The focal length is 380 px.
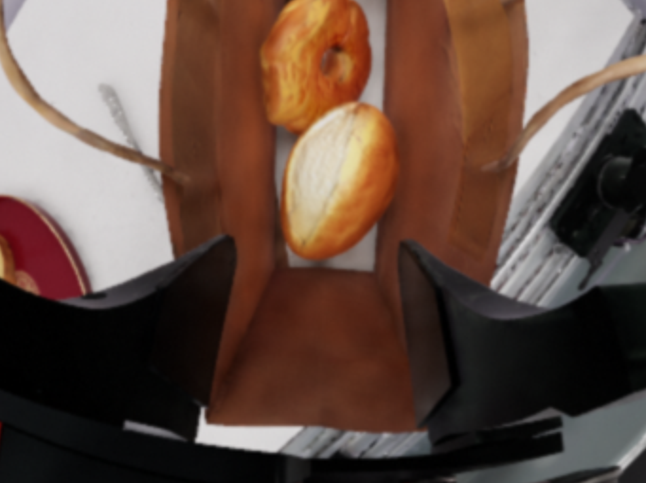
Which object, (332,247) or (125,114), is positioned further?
(125,114)

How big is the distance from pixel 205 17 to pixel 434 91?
151 mm

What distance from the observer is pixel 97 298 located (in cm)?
7.2

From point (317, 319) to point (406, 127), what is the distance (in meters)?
0.171

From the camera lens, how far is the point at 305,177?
0.298 m

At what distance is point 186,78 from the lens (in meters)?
0.153

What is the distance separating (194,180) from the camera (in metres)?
0.161

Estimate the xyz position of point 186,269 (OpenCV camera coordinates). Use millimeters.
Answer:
(-38, 8, 102)

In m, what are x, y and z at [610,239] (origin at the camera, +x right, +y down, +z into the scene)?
(0.373, 0.003, 0.394)

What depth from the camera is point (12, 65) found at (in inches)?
2.47

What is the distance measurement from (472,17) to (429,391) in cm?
16.7

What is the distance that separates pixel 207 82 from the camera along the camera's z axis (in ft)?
0.580

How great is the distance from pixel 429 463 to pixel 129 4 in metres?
0.513

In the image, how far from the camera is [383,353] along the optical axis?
24.4 cm

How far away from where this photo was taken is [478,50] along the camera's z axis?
0.160 m

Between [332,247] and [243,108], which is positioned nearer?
[243,108]
